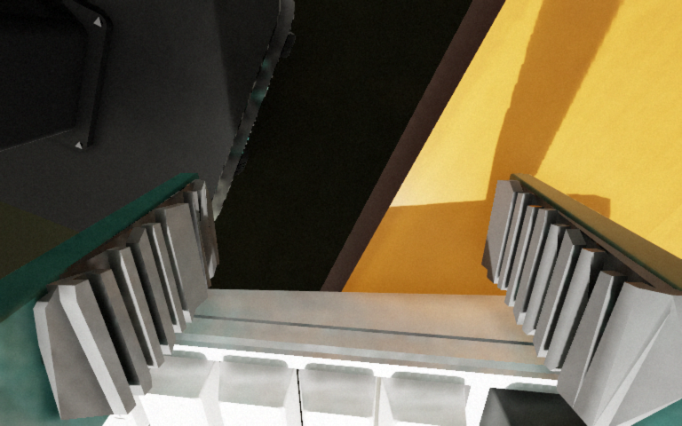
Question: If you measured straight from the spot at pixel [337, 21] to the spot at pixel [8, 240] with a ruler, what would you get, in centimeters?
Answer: 112.4cm

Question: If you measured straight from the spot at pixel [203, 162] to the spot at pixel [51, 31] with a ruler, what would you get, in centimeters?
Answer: 19.9cm

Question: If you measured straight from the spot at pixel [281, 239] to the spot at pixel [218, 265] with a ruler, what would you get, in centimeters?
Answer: 22.1cm

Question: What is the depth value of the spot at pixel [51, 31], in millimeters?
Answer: 339mm

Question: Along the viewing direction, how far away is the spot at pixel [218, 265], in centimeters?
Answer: 101.3cm

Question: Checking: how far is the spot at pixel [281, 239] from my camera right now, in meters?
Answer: 0.966m

